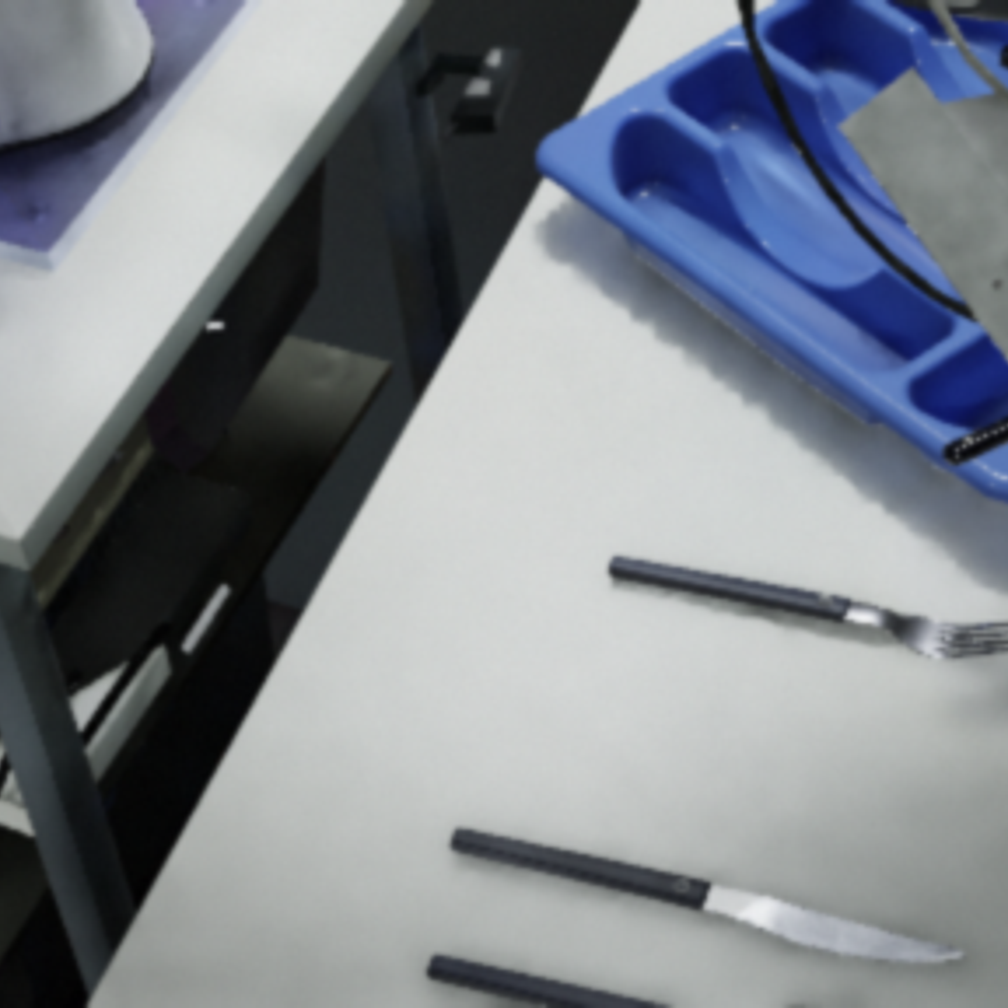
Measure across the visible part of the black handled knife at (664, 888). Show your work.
Actual size ≈ 20.9 cm
Endpoints: (455, 832), (938, 962)
Size in the image = sqrt((938 - 455)^2 + (962 - 832)^2) = 500 px
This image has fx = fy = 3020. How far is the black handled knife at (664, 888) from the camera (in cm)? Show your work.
Depth = focal length * actual size / size in the image = 3020 * 20.9 / 500 = 126.2 cm
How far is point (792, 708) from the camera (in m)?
1.335
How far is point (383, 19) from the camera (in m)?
1.687
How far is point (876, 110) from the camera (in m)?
1.175
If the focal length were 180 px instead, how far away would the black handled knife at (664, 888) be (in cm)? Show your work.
Depth = focal length * actual size / size in the image = 180 * 20.9 / 500 = 7.5 cm
